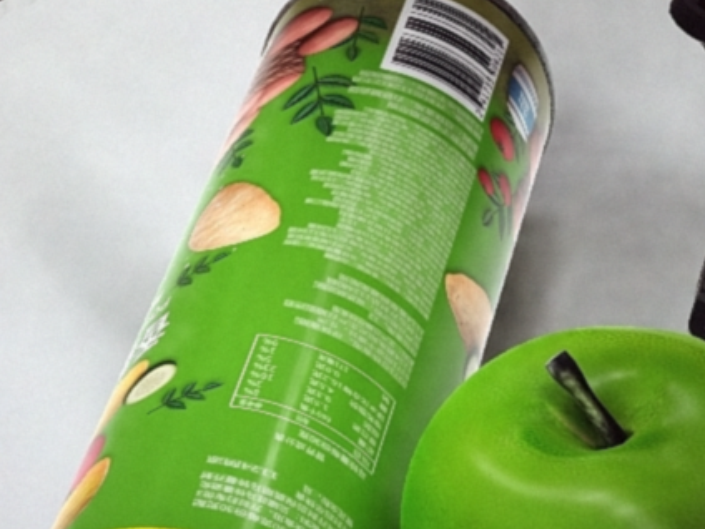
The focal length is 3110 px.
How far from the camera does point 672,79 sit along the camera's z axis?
0.751 m

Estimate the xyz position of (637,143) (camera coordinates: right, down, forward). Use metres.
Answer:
(0.067, -0.028, 0.731)

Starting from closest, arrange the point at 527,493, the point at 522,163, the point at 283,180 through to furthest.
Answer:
the point at 527,493, the point at 283,180, the point at 522,163

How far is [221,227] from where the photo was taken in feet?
2.020

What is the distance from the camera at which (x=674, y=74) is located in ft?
2.471

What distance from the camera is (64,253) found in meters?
0.755

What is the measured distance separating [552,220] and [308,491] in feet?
0.591

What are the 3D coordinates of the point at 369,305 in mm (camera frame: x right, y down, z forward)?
(3, 8, 593)

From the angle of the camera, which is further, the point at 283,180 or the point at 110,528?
the point at 283,180

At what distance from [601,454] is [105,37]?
0.353 meters

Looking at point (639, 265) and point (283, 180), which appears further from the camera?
point (639, 265)

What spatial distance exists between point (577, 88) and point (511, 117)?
9.3 cm

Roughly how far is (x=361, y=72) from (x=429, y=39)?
2.2 cm

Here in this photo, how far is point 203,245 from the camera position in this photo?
0.614m

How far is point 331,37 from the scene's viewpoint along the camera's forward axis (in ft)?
2.190

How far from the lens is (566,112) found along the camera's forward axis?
0.751m

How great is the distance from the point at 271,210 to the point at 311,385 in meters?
0.055

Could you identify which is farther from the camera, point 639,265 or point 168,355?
point 639,265

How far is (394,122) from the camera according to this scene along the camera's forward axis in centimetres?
63.9

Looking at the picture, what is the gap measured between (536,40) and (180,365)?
0.504 ft

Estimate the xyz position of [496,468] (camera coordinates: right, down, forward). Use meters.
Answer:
(0.024, 0.034, 0.523)

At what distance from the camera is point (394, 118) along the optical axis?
0.640 meters

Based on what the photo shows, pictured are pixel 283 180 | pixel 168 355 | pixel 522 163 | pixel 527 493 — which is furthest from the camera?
pixel 522 163
